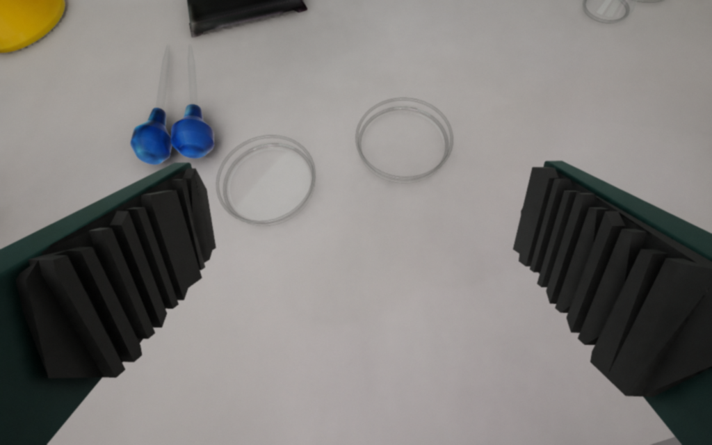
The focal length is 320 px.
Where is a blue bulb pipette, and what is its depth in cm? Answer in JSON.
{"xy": [191, 138], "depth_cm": 27.8}
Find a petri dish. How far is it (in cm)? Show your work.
Location: (409, 135)
Opposite edges: (355, 140), (453, 140)
Size in the image = 453 - 355 = 98 px
Actual size: about 8.6 cm
Distance from the camera = focal length * actual size / size in the image = 320 * 8.6 / 98 = 28.1 cm
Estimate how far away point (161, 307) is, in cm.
6.4
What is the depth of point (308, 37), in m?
0.355
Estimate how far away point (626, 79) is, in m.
0.315
